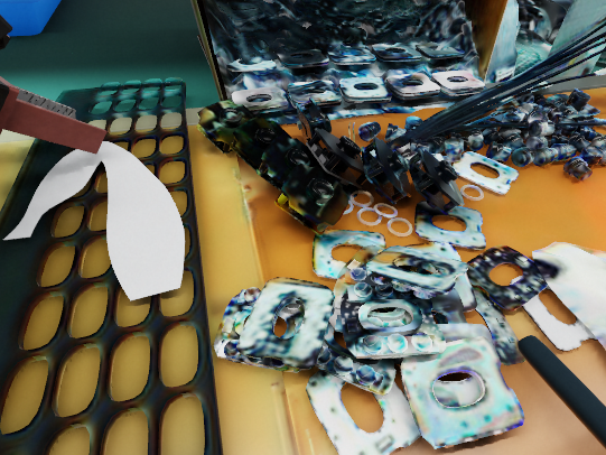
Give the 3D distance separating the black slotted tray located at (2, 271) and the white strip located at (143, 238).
Best guess: 3.1 in.
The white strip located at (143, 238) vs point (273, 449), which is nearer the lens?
Point (273, 449) is nearer the lens.
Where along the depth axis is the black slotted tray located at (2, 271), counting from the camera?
Close to 9.0 in.
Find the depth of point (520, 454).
6.7 in, roughly.
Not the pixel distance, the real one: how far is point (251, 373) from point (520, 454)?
About 5.2 in apart.
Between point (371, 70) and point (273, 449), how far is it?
Close to 14.8 in.
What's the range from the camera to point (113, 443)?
That's 6.8 in.
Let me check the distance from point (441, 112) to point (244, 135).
approx 7.5 in
